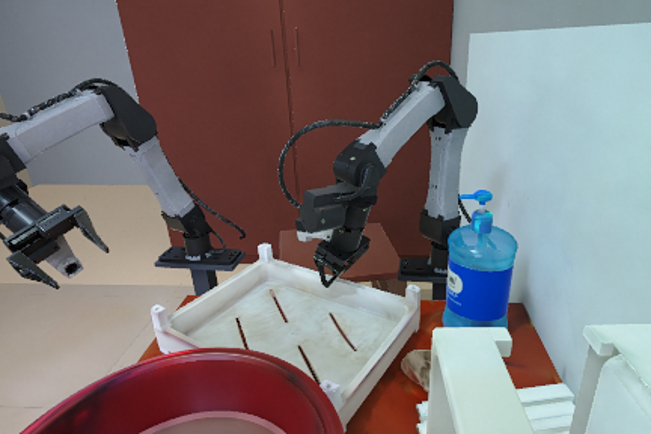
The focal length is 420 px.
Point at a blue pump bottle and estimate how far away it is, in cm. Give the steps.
Location: (473, 288)
Endpoints: (447, 275), (512, 279)
Apparent span = sqrt((512 - 447)^2 + (279 - 275)^2) = 65 px
Real span: about 10.9 cm
Distance = focal length * real span / apparent span = 420 * 10.9 / 65 = 70.4 cm
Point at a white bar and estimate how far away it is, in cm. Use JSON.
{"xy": [546, 394], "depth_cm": 62.2}
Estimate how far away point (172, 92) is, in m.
1.734
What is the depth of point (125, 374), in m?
0.539
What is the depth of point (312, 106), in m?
1.726
